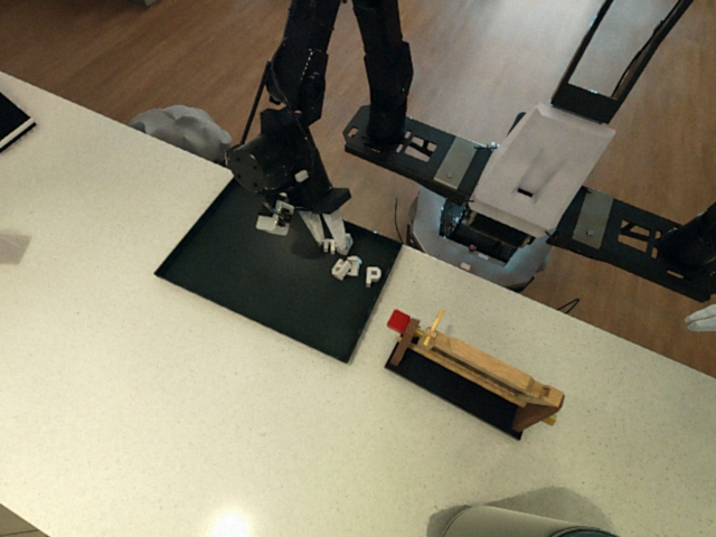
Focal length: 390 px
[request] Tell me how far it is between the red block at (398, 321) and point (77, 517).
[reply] They're about 46.7 centimetres apart.
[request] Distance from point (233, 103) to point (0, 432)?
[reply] 190.0 centimetres
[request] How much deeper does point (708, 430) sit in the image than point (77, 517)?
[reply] Roughly 9.9 centimetres.
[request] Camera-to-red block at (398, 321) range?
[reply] Depth: 51.3 centimetres.
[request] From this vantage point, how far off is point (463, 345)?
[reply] Around 46.5 centimetres.
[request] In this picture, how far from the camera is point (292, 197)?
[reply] 55.2 centimetres.
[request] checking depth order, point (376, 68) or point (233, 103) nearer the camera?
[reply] Should be point (376, 68).
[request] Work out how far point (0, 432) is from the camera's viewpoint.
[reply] 51.8 centimetres.
